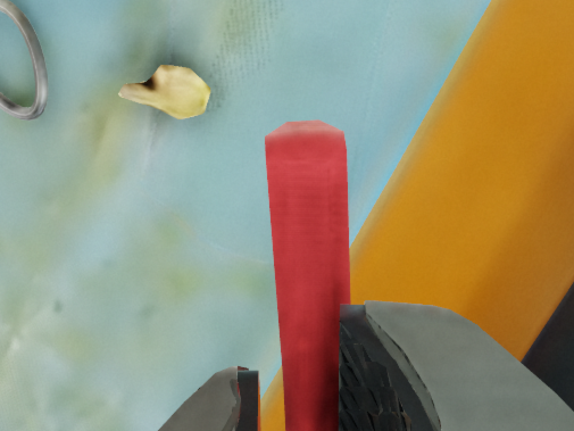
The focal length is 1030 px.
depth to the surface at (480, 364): 90 millimetres
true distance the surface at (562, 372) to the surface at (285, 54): 87 millimetres
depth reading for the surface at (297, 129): 109 millimetres
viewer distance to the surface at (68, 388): 250 millimetres
